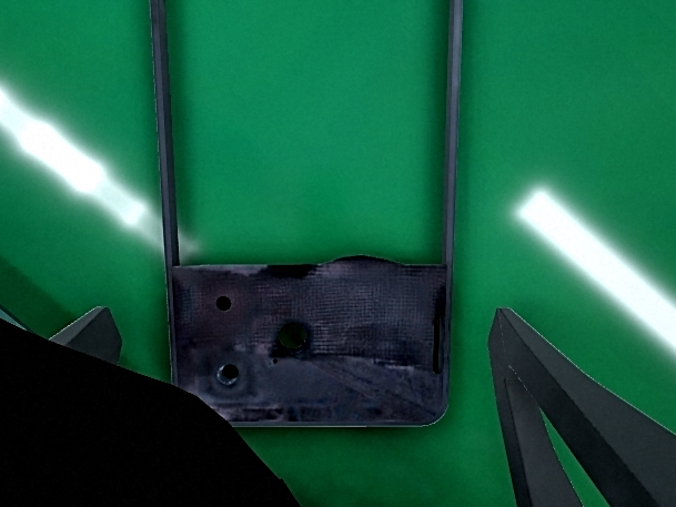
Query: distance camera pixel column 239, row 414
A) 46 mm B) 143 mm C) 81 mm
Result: B) 143 mm
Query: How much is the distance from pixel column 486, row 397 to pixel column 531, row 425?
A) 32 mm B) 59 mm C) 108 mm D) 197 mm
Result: A) 32 mm
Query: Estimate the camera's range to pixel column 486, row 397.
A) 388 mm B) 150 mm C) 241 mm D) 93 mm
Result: B) 150 mm
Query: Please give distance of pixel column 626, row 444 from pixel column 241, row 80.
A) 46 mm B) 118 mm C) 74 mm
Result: B) 118 mm
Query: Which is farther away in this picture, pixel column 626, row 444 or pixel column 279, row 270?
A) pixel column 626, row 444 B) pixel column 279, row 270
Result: B) pixel column 279, row 270
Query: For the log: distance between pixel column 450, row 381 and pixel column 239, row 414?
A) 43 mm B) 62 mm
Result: B) 62 mm
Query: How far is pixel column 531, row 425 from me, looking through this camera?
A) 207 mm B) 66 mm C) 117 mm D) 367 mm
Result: C) 117 mm
